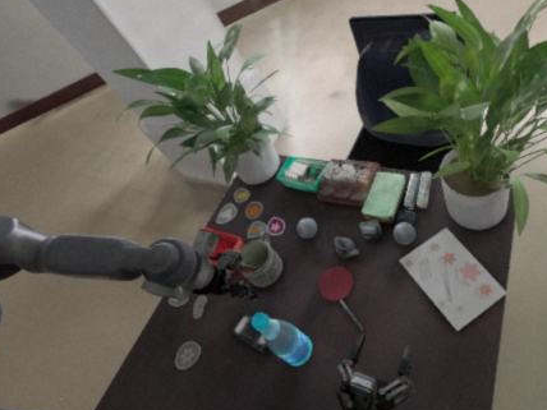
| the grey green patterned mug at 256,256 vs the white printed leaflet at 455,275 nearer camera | The white printed leaflet. |
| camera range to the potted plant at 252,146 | 1191 millimeters. |
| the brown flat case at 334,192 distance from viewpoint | 1149 millimeters. |
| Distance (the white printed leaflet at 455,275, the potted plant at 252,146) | 663 millimeters. |
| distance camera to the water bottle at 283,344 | 872 millimeters. |
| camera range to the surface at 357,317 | 972 millimeters. |
